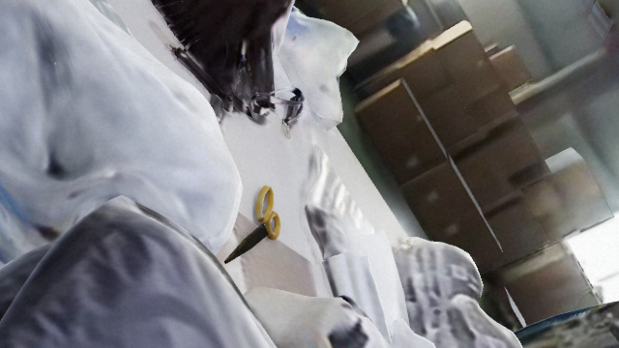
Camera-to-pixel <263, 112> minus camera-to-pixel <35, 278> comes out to 856 millimeters.
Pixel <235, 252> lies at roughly 734 millimeters from the camera.
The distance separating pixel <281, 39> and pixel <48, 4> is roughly 753 millimeters.
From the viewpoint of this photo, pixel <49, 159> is 457 millimeters away.
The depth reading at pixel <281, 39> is 1112 millimeters.
